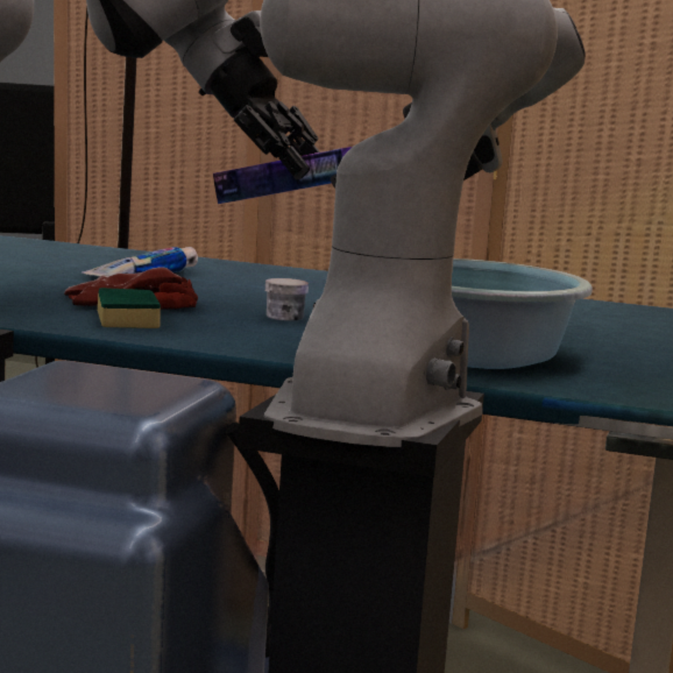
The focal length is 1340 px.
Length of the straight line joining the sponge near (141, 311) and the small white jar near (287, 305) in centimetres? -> 20 centimetres.
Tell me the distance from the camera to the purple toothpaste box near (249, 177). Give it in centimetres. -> 170 centimetres.
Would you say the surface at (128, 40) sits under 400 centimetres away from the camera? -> Yep.
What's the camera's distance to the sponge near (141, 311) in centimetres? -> 159 centimetres.
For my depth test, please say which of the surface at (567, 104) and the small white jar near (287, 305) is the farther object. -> The surface at (567, 104).
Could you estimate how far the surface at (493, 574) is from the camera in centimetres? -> 268 centimetres.
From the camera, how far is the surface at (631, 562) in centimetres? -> 242 centimetres.
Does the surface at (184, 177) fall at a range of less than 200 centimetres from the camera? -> Nope.
